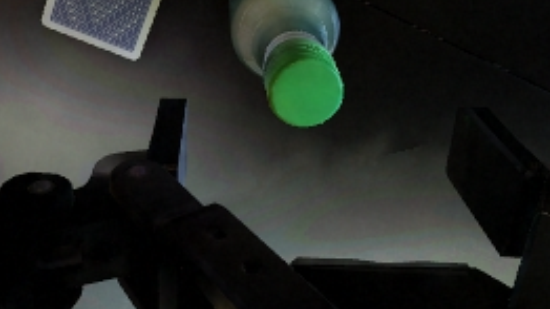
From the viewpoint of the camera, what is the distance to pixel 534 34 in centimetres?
37.1

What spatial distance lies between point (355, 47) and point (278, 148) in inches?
3.28

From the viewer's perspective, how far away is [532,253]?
97 millimetres

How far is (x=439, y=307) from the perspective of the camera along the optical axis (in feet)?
0.308

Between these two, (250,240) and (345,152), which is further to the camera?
(345,152)

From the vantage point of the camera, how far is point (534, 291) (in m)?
0.089

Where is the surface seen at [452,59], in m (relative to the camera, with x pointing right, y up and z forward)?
(0.107, 0.059, 0.374)

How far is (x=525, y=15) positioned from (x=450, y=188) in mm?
122

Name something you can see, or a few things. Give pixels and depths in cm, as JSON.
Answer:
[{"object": "translucent bottle", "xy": [278, 1], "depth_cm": 23.7}]

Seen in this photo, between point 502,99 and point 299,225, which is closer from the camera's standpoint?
point 502,99

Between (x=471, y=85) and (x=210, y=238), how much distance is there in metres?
0.324

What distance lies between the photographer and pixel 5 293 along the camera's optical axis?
85 mm

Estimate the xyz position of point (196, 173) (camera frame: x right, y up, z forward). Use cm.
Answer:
(-5.4, -1.3, 39.9)

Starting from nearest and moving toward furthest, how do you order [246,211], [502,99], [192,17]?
[192,17]
[502,99]
[246,211]

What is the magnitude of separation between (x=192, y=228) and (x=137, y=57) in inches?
10.93

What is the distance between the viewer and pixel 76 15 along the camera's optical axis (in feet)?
1.105

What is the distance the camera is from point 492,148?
5.71 inches

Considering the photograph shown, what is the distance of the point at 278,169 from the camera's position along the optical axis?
403 mm
